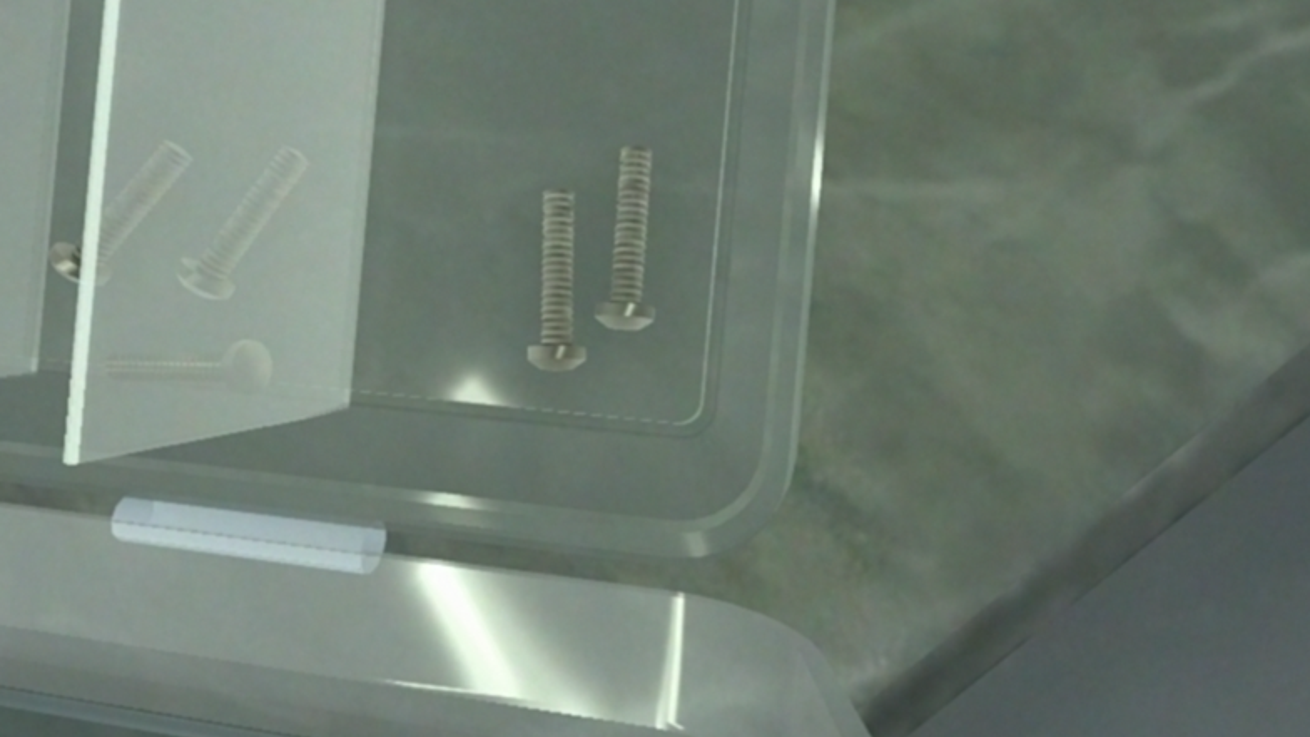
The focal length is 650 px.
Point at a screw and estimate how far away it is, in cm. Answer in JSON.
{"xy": [627, 266], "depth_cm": 7.8}
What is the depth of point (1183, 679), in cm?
9.3
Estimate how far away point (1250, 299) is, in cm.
7.7
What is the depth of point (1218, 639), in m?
0.094
